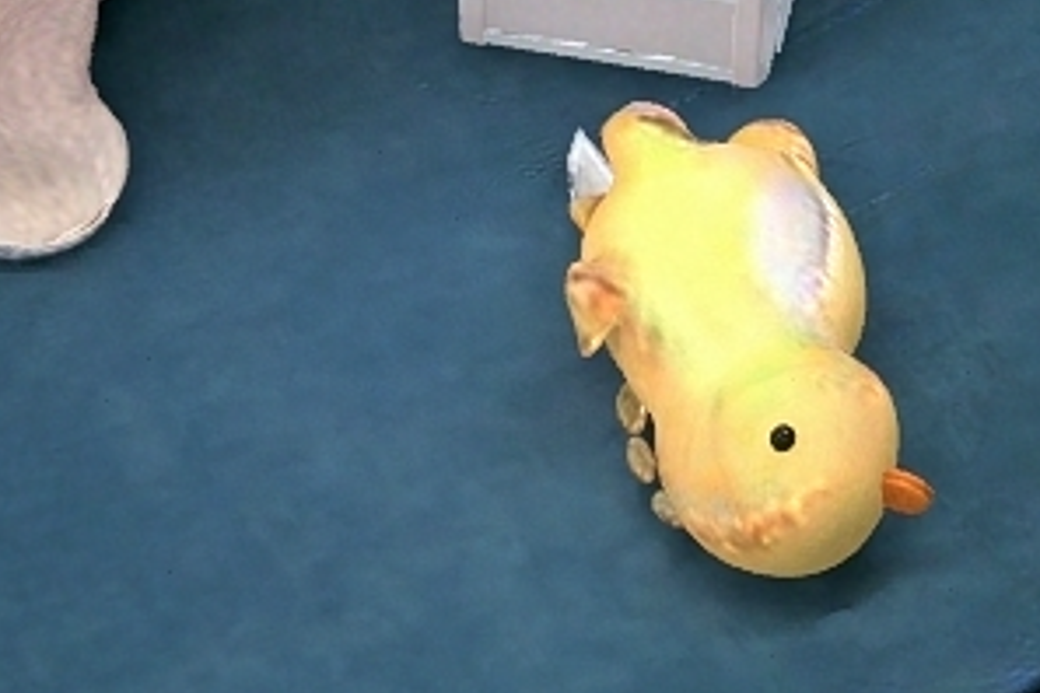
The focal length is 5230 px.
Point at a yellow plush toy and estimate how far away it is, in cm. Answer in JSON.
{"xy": [814, 439], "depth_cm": 211.9}
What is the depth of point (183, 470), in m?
2.207
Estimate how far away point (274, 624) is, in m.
2.168
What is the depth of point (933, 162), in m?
2.292
